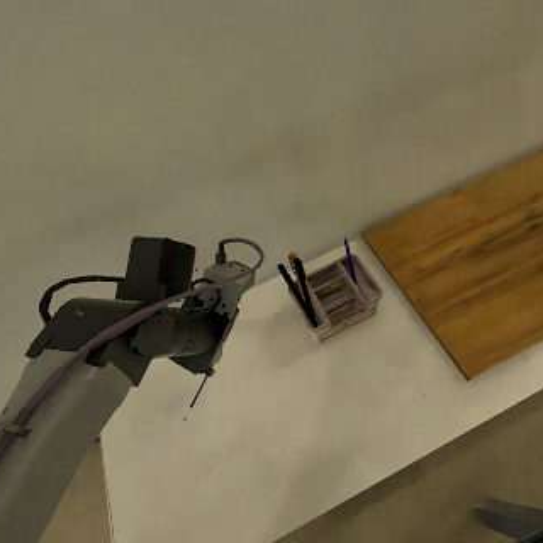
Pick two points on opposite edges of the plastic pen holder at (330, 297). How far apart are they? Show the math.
True span ≈ 14.2 cm
Opposite edges: (300, 315), (374, 278)
Span in the image = sqrt((374 - 300)^2 + (315 - 278)^2) = 83 px
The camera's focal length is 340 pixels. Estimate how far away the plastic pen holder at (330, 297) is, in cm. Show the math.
Distance = focal length * true span / span in the image = 340 * 14.2 / 83 = 58.2 cm
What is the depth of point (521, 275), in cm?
62.1
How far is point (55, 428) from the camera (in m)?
0.224
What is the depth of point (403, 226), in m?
0.704
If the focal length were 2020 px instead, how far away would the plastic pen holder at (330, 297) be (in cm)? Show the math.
Distance = focal length * true span / span in the image = 2020 * 14.2 / 83 = 345.6 cm
